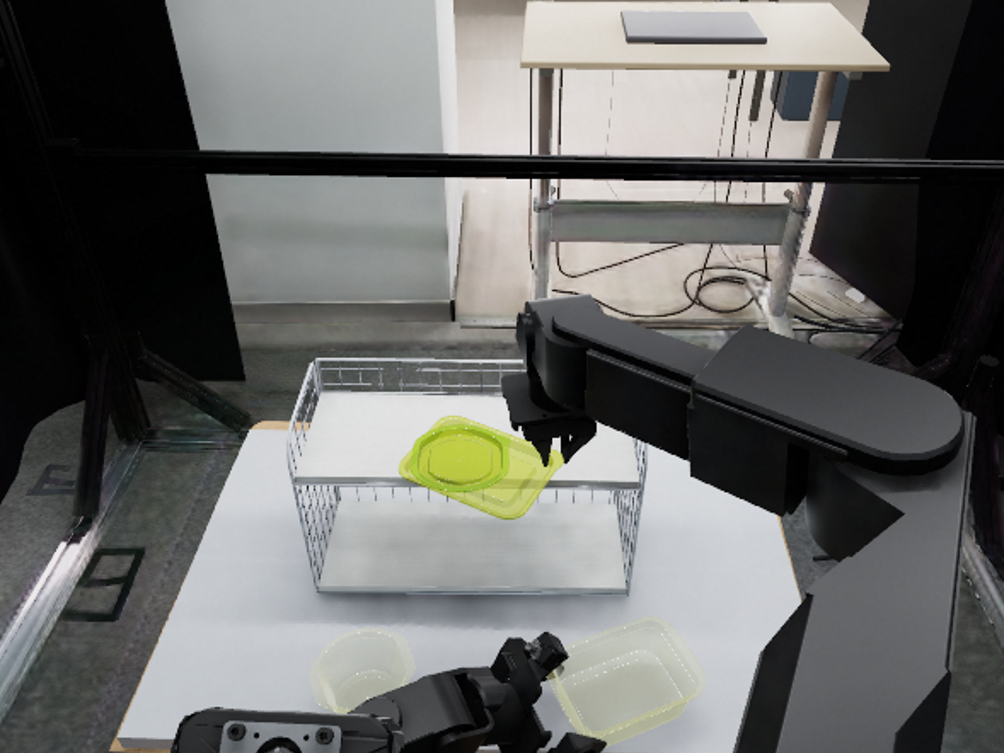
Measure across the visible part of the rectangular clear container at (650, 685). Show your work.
Real size: about 16.1 cm
Opposite edges: (560, 707), (691, 651)
Apparent size = sqrt((691 - 560)^2 + (707 - 651)^2) = 142 px
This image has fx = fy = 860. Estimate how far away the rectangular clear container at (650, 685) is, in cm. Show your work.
Distance = focal length * real size / apparent size = 860 * 16.1 / 142 = 97.5 cm
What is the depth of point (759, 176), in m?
1.71
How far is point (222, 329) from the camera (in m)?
2.10
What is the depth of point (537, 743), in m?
0.82
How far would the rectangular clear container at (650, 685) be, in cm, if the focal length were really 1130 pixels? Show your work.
Distance = focal length * real size / apparent size = 1130 * 16.1 / 142 = 128.1 cm
